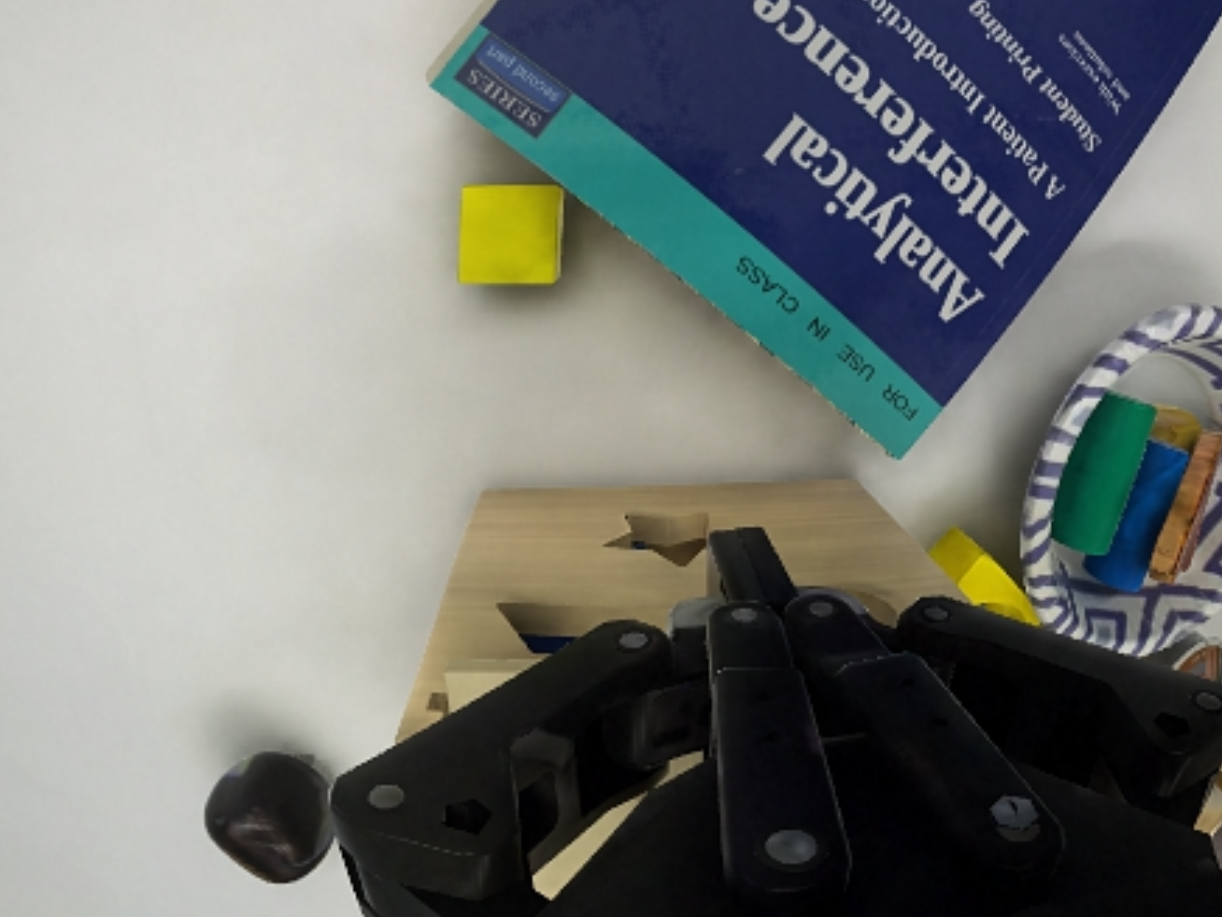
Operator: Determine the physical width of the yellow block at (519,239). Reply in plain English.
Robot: About 0.03 metres across.
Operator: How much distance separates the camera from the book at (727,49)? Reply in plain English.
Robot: About 0.20 metres from the camera.
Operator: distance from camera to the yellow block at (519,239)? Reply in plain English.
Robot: Depth: 0.22 metres.
